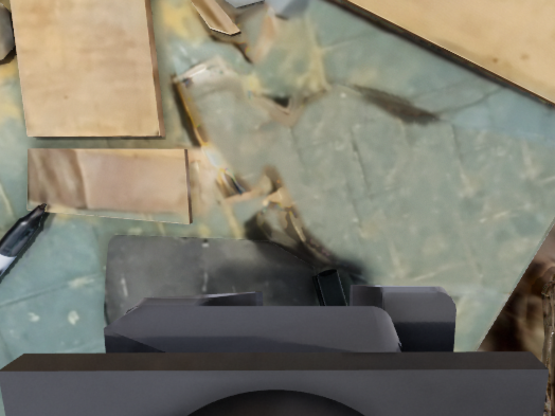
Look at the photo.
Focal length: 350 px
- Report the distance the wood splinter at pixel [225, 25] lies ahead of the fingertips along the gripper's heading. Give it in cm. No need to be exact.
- About 6 centimetres
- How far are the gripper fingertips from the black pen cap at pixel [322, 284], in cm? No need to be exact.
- About 5 centimetres
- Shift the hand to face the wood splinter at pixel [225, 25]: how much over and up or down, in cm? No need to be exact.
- 5 centimetres to the left, 15 centimetres up
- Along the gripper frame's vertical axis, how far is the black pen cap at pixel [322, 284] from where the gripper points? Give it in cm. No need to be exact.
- 1 centimetre down
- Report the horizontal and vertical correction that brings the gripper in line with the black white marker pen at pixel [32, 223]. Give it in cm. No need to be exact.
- 17 centimetres to the left, 3 centimetres up
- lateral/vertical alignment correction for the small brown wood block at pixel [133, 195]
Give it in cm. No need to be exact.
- 11 centimetres to the left, 5 centimetres up
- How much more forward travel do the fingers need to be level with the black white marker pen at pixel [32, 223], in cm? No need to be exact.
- About 5 centimetres
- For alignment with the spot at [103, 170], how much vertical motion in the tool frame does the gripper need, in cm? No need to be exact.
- 6 centimetres up
